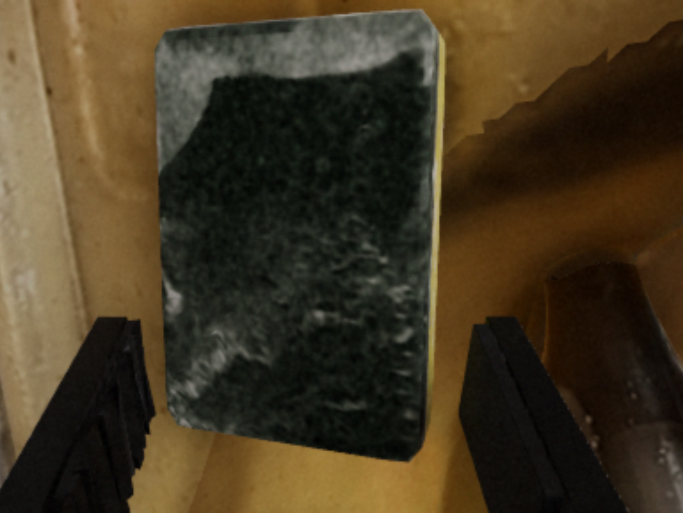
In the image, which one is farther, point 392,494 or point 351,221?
point 392,494

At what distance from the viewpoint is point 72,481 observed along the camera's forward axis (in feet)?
0.302

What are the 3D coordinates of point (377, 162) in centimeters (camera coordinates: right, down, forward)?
(0.8, -2.0, 13.1)

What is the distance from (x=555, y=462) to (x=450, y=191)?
8.8cm

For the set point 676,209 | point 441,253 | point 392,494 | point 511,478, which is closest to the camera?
point 511,478

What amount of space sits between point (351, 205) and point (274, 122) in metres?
0.026

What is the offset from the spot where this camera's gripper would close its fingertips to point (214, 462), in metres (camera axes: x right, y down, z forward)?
(-0.032, 0.038, 0.048)

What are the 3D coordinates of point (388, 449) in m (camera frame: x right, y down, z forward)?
(0.011, 0.045, 0.141)

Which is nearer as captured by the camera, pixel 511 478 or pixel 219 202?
pixel 511 478

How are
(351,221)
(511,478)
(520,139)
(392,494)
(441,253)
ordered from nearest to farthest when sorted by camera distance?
(511,478) < (351,221) < (520,139) < (441,253) < (392,494)

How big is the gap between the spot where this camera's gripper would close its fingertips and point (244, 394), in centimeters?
2.1

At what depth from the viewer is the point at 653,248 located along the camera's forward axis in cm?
26.4

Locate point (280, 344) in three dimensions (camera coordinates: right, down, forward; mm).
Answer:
(-15, 21, 144)

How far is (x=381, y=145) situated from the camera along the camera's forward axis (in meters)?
0.130

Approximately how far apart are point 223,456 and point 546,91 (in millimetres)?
139

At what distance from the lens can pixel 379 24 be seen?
126 mm

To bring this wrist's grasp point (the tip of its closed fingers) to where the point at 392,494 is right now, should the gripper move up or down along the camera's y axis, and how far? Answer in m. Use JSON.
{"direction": "down", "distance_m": 0.088}

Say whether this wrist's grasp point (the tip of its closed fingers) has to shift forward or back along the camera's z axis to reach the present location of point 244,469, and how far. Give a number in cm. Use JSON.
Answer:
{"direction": "forward", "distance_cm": 6.5}

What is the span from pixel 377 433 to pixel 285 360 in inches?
1.07

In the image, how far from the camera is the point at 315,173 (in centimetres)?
13.5

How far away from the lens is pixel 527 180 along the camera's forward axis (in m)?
0.193

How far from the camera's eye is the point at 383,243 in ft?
0.437

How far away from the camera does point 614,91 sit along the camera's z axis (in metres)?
0.155

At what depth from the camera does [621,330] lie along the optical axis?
244mm

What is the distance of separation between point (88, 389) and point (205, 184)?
0.055m

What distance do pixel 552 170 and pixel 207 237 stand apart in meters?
0.112
